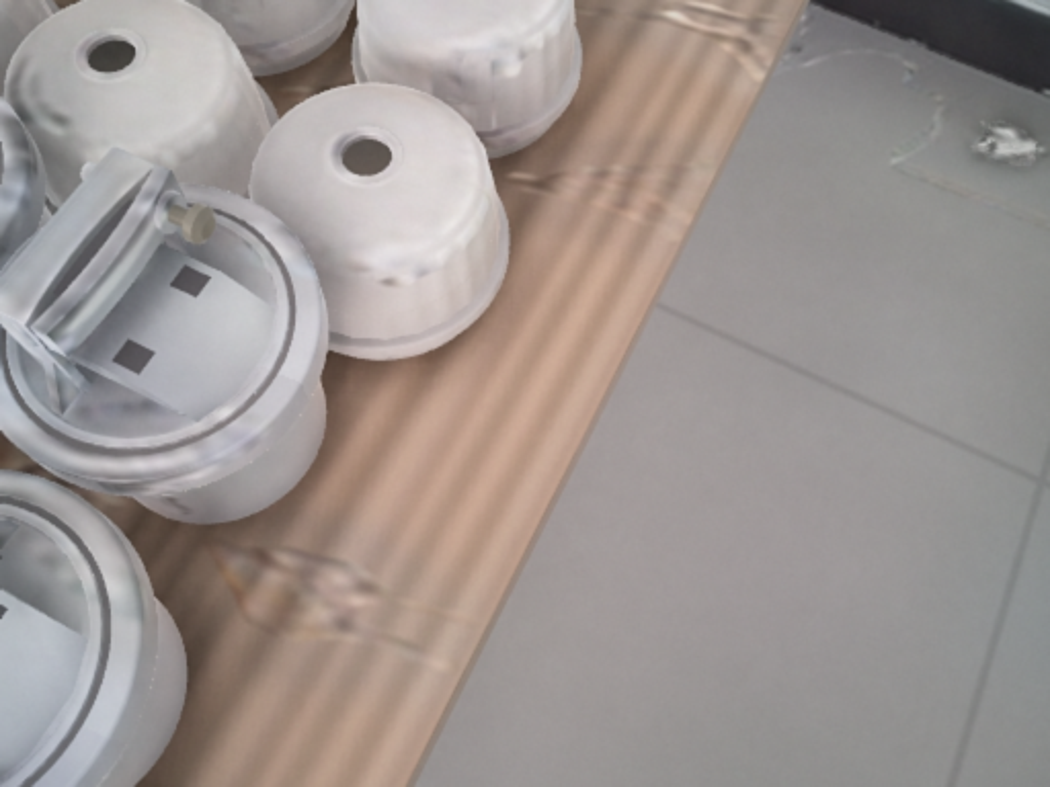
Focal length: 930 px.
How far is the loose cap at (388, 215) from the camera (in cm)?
16.5
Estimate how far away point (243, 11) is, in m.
0.19
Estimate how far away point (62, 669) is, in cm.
11.6
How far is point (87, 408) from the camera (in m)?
0.13
